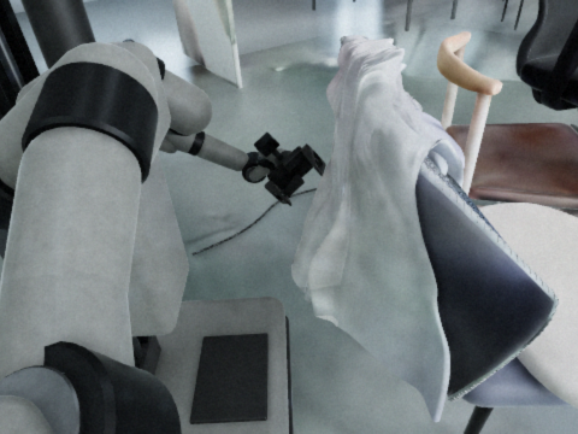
<question>Camera distance of the white garment at (x=364, y=289)?</question>
<answer>0.533m</answer>
<question>Depth to the point at (x=411, y=117), please.</question>
<answer>0.412m</answer>
<question>Need the closer of the point at (x=397, y=408) and the point at (x=178, y=180) to the camera.</question>
<answer>the point at (x=397, y=408)</answer>
<question>Is it the point at (x=429, y=232) or the point at (x=105, y=70) that's farther from the camera?</question>
<answer>the point at (x=429, y=232)</answer>
<question>I'd like the distance from the camera to the point at (x=463, y=145).</question>
<answer>1.117m</answer>
